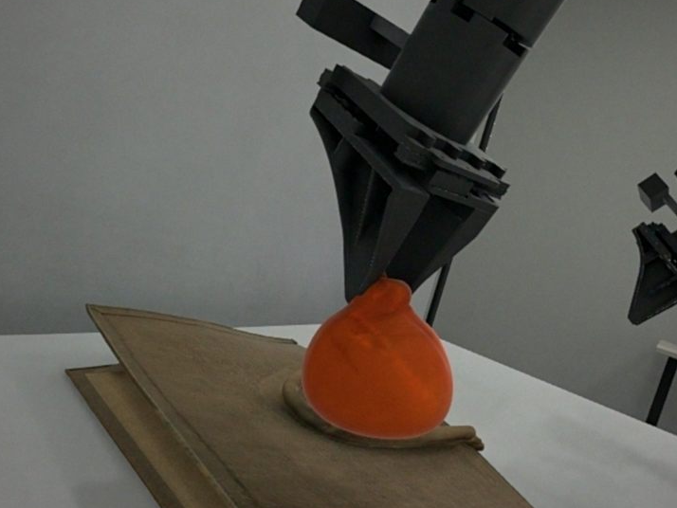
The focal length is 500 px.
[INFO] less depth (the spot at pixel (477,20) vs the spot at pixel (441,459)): the spot at pixel (477,20)
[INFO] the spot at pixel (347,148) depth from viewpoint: 273 mm
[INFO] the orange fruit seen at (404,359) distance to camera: 242 mm
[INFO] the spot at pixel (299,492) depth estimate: 298 mm
